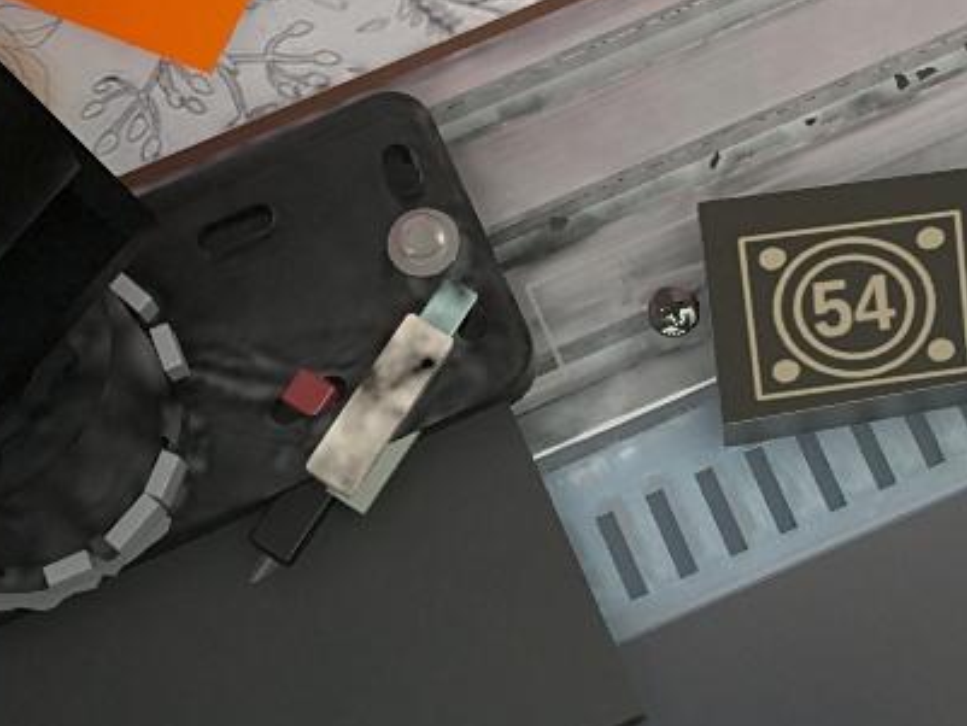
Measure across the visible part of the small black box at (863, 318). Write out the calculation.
Actual size ≈ 4.8 cm
Endpoints: (846, 183), (877, 421)
Apparent size = √((877 − 846)² + (421 − 183)²) = 240 px
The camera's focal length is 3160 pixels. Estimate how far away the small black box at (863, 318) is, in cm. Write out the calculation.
Distance from the camera = focal length × actual size ÷ apparent size = 3160 × 4.8 ÷ 240 = 63.2 cm
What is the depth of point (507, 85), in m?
0.680
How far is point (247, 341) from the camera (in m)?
0.636
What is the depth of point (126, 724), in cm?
61.9
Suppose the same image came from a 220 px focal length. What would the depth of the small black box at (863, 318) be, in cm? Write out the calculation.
Distance from the camera = focal length × actual size ÷ apparent size = 220 × 4.8 ÷ 240 = 4.4 cm
